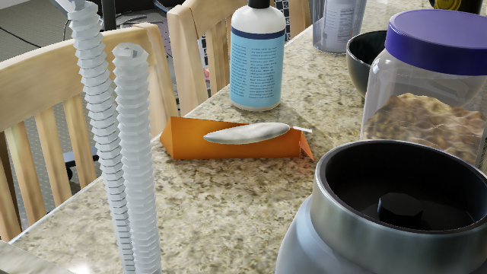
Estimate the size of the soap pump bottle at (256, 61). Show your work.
Real size ≈ 12.7 cm
Endpoints: (255, 110), (258, 9)
Size in pixels = √((258 − 255)² + (110 − 9)²) = 101 px
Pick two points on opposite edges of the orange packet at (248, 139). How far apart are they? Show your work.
Real size ≈ 16.3 cm
Endpoints: (159, 137), (306, 141)
Size in pixels = √((306 − 159)² + (141 − 137)²) = 147 px
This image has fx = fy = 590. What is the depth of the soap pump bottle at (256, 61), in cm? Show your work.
Depth = focal length × real size / size in pixels = 590 × 12.7 / 101 = 74.2 cm
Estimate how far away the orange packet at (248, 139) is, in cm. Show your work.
Depth = focal length × real size / size in pixels = 590 × 16.3 / 147 = 65.4 cm
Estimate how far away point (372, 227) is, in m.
0.362
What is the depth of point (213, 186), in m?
0.600
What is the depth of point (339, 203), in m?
0.381
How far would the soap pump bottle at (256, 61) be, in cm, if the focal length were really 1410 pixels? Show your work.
Depth = focal length × real size / size in pixels = 1410 × 12.7 / 101 = 177.3 cm
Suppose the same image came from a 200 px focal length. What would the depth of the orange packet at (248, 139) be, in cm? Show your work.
Depth = focal length × real size / size in pixels = 200 × 16.3 / 147 = 22.2 cm
